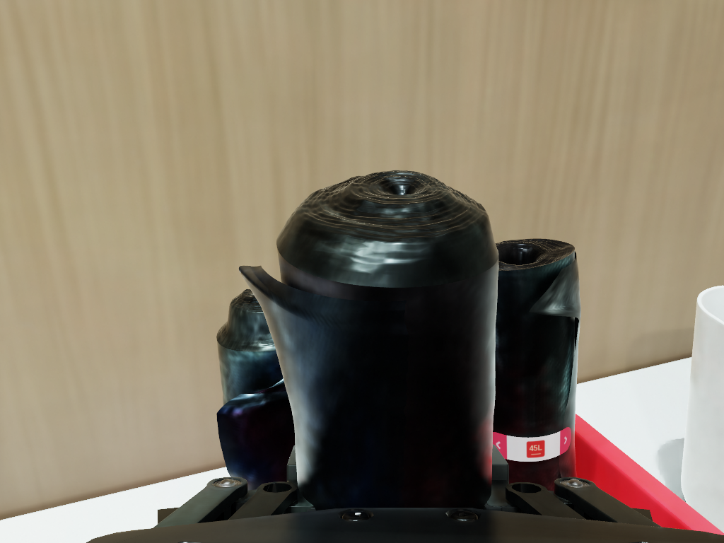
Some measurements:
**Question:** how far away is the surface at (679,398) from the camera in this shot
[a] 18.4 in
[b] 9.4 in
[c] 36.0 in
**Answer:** a

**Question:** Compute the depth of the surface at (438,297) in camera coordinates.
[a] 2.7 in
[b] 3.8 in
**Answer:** b

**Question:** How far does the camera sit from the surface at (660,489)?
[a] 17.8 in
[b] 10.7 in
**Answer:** b

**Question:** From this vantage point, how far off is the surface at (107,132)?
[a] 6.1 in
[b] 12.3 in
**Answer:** b

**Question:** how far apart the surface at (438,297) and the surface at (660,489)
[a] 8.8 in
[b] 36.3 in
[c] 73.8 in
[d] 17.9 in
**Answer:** a

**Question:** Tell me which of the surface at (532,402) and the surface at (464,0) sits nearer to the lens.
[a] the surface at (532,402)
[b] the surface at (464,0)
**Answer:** a

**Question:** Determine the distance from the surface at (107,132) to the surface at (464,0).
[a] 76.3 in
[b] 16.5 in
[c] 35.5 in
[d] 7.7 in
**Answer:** d

